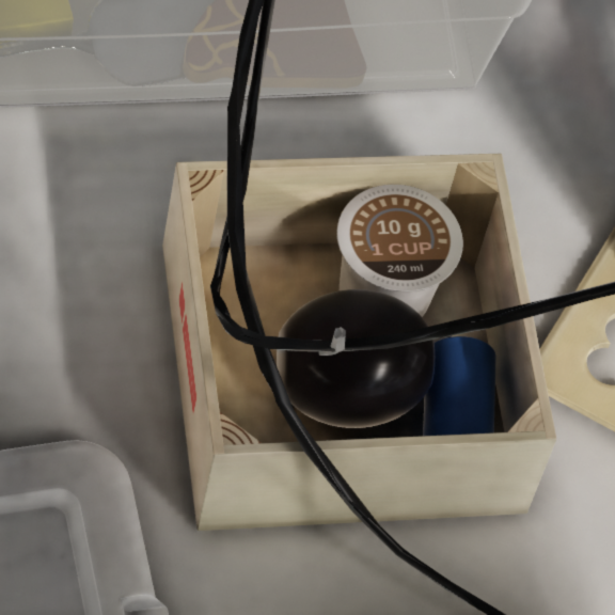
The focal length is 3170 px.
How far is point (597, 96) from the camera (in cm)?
136.7
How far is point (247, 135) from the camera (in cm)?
111.7
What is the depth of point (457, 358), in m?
1.250
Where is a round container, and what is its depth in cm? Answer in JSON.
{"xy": [376, 247], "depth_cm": 125.2}
